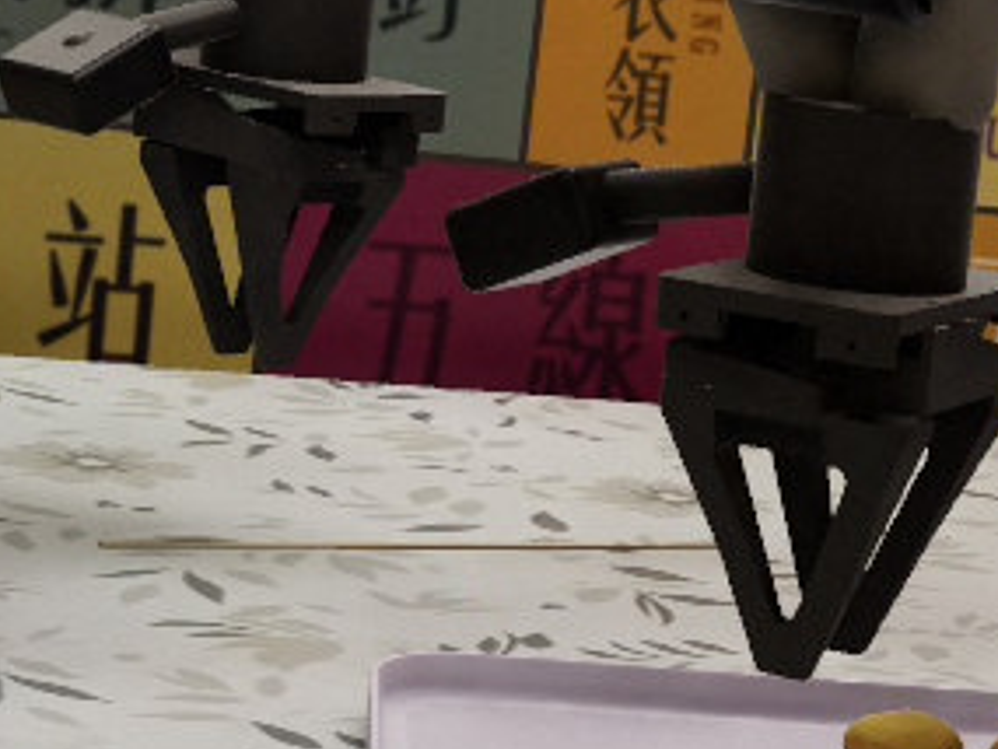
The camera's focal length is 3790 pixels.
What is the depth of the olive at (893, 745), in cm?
112.4
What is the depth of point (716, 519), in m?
0.95
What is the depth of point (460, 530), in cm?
140.5
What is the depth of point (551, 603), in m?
1.31
